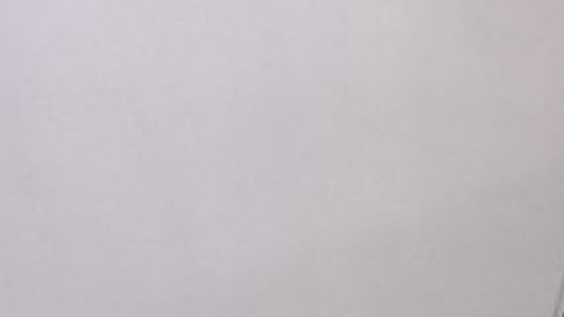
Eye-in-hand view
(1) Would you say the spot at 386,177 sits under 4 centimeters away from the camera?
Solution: No
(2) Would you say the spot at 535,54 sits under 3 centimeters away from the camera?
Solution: No
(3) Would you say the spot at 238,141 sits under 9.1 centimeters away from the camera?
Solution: Yes
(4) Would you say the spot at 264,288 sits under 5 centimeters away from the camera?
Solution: No
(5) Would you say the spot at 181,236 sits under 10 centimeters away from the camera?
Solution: Yes
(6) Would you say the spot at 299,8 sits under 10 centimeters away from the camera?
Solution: Yes
